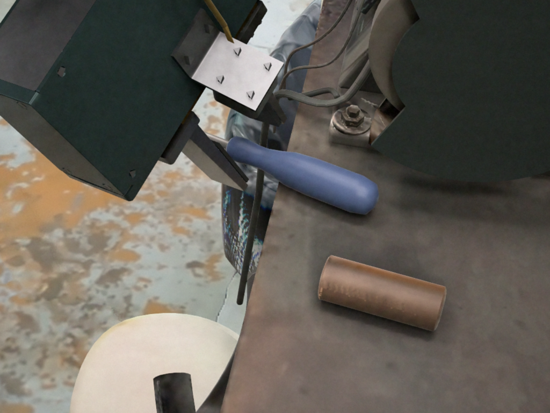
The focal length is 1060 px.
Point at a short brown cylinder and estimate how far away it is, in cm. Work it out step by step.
Location: (427, 302)
Opposite edges: (320, 276), (442, 310)
Size in pixels = √((442 − 320)² + (310 − 276)²) = 127 px
Real size ≈ 6.0 cm
Distance = focal length × real size / size in pixels = 1060 × 6.0 / 127 = 50.1 cm
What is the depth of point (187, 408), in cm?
74.7
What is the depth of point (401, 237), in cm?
55.3
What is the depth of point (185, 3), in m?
0.47
